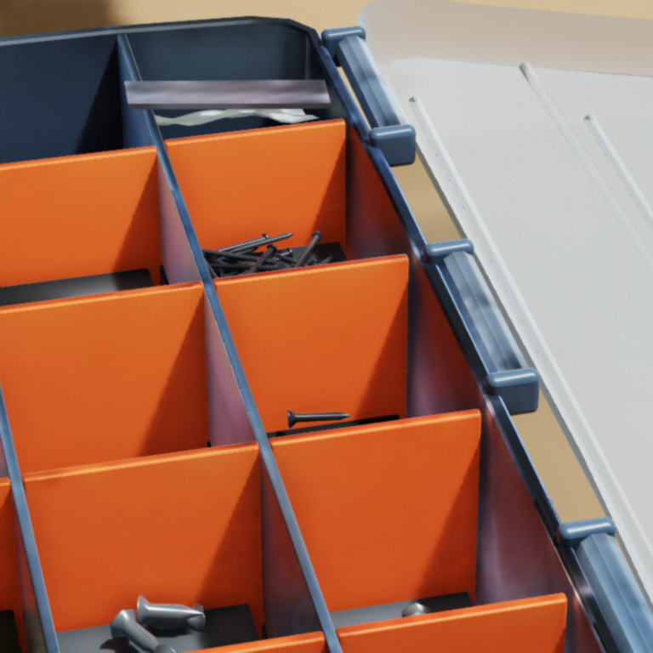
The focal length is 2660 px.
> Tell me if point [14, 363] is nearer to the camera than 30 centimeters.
no
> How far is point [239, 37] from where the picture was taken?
66.3 centimeters
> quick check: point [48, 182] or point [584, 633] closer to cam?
point [584, 633]
